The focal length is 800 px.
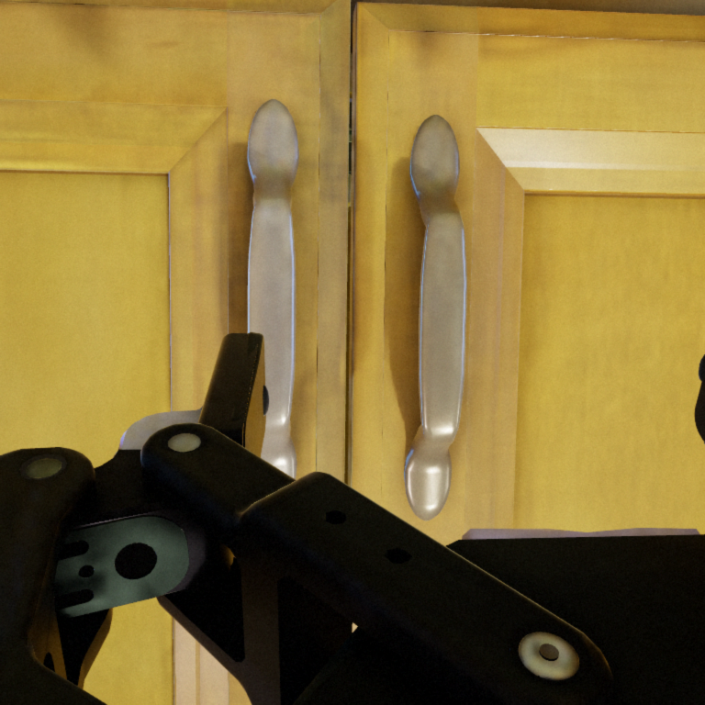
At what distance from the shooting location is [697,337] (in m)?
0.277

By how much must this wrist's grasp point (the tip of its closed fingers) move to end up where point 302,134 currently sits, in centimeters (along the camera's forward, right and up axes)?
(7.7, -4.1, 6.6)

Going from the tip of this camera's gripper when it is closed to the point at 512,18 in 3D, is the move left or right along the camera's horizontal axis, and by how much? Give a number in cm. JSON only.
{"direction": "right", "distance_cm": 2.5}

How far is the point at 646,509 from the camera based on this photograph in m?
0.282

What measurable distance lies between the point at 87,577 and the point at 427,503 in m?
0.168

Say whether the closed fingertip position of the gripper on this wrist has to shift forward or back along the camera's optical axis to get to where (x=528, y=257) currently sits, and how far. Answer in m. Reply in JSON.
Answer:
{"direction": "forward", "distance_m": 0.100}

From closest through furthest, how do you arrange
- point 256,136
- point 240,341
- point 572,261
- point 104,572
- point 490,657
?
point 490,657 < point 104,572 < point 240,341 < point 256,136 < point 572,261

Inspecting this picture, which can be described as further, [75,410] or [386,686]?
[75,410]

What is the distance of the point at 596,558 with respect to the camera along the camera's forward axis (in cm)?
9.2

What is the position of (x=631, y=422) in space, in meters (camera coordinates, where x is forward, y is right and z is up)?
(0.278, 0.097, -0.025)

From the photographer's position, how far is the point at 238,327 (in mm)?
251

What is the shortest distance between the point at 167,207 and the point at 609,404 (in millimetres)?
164

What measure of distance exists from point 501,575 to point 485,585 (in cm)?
1.2

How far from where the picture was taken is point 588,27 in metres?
0.252

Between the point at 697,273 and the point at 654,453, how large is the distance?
64 millimetres

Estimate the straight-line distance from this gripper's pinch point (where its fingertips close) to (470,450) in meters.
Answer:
0.102

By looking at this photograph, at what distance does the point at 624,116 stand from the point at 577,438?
108mm

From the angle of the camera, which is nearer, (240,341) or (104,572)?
(104,572)

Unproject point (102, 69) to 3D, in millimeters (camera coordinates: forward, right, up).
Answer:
(239, -75, 85)

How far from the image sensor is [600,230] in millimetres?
270

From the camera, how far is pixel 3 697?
7.0 centimetres

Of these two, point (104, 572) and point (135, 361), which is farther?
point (135, 361)

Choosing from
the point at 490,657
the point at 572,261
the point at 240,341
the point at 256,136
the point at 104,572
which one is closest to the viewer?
the point at 490,657

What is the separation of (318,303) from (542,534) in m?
0.162

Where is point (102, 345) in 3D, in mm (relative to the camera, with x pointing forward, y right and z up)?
(259, -81, 2)

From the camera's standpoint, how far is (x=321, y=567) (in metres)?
0.082

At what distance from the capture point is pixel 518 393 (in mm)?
274
